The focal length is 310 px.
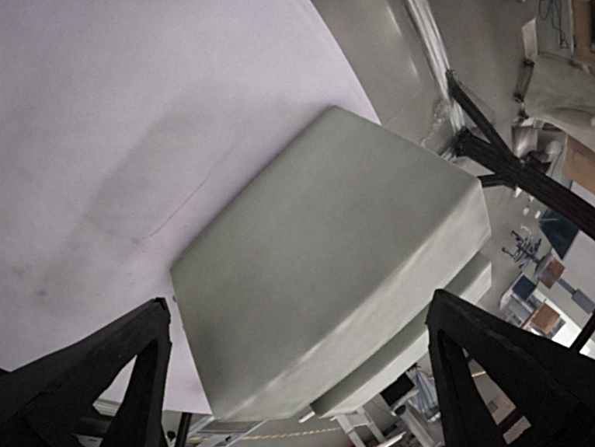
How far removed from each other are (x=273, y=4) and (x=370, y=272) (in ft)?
0.638

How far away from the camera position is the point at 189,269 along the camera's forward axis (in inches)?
9.84

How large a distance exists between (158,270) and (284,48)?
0.220 m

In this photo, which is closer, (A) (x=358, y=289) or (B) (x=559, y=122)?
(A) (x=358, y=289)

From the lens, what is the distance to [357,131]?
0.220 metres

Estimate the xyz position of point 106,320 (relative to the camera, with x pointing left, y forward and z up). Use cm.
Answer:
(19.6, 26.5, -10.0)

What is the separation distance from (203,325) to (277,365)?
0.242ft

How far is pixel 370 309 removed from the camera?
0.162 m

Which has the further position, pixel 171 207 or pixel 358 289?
pixel 171 207

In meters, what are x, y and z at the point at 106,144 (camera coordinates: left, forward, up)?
(0.136, 0.186, 0.056)

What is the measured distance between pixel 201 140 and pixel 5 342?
1.016 feet

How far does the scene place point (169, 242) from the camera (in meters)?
0.256

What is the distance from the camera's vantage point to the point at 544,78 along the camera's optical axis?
1.201 meters

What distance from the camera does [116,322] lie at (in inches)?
2.93

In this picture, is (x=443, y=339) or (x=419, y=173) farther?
(x=419, y=173)

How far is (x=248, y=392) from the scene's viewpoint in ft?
0.528

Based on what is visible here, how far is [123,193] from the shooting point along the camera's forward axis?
8.35 inches
